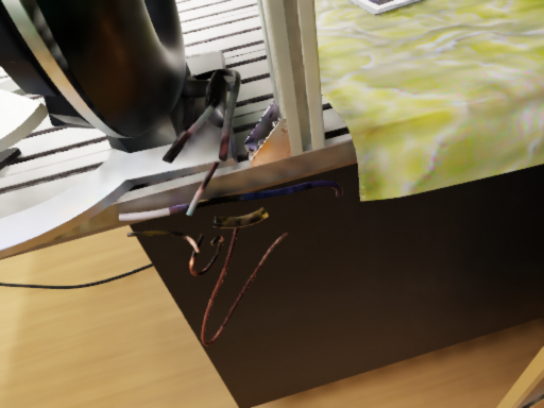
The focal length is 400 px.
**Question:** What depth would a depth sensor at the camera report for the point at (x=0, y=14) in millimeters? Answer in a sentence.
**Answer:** The distance from the camera to the point at (x=0, y=14) is 192 millimeters.

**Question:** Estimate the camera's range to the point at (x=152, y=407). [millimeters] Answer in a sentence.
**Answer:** The distance between the lens and the point at (x=152, y=407) is 937 millimeters.

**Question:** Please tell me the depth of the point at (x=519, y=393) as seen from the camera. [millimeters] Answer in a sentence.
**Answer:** From the viewpoint of this photo, the point at (x=519, y=393) is 580 millimeters away.

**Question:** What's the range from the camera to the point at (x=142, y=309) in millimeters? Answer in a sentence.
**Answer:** The depth at the point at (x=142, y=309) is 1126 millimeters.

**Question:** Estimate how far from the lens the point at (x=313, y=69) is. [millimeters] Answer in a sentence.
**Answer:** The point at (x=313, y=69) sits 272 millimeters from the camera.

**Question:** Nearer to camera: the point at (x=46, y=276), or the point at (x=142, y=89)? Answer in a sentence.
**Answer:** Comparing how far the point at (x=46, y=276) and the point at (x=142, y=89) are from the camera, the nearer is the point at (x=142, y=89).

